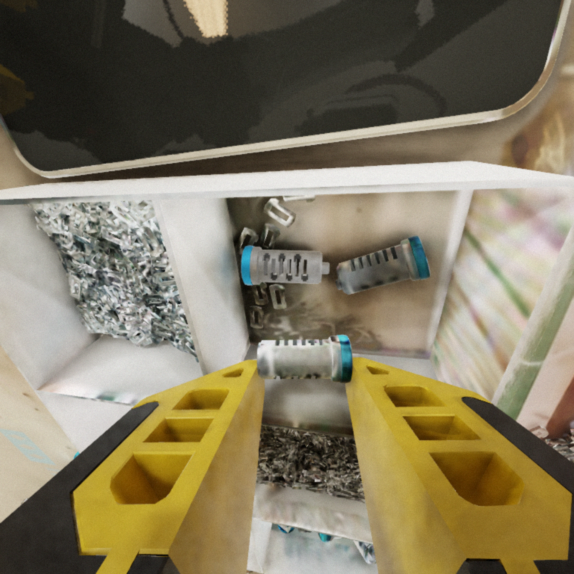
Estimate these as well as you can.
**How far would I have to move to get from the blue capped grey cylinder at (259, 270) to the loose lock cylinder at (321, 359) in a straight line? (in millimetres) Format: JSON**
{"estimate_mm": 39}

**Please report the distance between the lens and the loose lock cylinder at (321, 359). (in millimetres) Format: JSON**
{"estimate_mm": 84}

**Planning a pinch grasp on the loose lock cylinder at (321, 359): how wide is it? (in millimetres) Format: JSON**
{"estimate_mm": 13}

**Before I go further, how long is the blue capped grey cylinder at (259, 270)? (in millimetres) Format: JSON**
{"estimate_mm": 32}

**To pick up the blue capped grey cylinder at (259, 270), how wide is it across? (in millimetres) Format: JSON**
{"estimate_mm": 12}

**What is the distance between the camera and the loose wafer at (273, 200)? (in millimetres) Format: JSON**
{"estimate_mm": 99}

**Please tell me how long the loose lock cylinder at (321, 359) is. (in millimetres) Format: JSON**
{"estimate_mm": 29}

